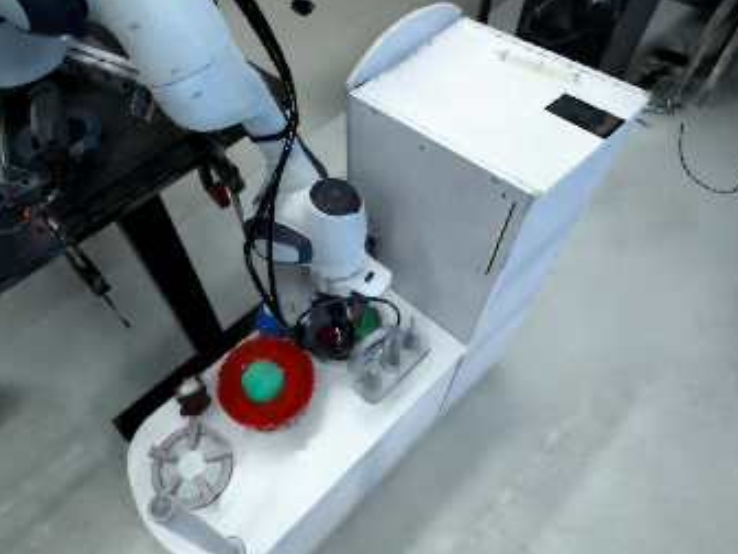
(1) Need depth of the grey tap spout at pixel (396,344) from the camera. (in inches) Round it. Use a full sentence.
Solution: The image puts the grey tap spout at pixel (396,344) at a depth of 31 in.
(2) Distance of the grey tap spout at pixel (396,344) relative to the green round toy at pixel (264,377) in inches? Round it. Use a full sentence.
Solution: The actual distance between the green round toy at pixel (264,377) and the grey tap spout at pixel (396,344) is close to 8 in.
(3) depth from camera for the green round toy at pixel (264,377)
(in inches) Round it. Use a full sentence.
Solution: The camera is separated from the green round toy at pixel (264,377) by 30 in.
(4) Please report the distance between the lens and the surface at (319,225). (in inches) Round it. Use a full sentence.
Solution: In camera coordinates, the surface at (319,225) has a depth of 26 in.
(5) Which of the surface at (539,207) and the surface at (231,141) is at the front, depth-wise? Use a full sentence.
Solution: Of the surface at (539,207) and the surface at (231,141), the lower depth value goes to the surface at (539,207).
